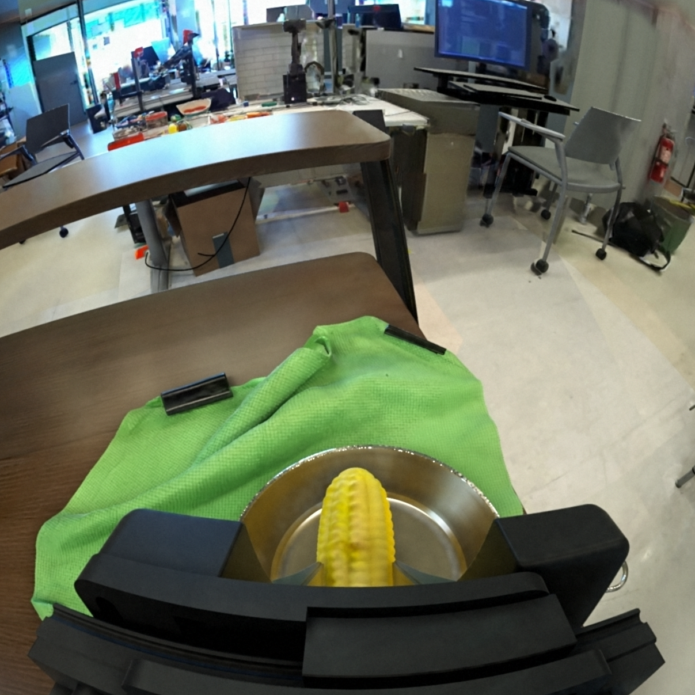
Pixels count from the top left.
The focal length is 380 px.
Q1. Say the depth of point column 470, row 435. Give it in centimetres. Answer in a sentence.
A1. The range from the camera to point column 470, row 435 is 22.8cm.

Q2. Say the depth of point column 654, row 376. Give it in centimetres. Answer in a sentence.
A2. The range from the camera to point column 654, row 376 is 115.2cm.

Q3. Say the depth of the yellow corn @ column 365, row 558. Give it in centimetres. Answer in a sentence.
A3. The range from the camera to the yellow corn @ column 365, row 558 is 12.9cm.

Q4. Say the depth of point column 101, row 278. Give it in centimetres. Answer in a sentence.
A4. The range from the camera to point column 101, row 278 is 155.8cm.

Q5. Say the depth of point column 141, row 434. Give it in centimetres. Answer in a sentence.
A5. The range from the camera to point column 141, row 434 is 22.8cm.

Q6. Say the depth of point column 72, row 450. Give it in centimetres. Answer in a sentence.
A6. The range from the camera to point column 72, row 450 is 21.7cm.

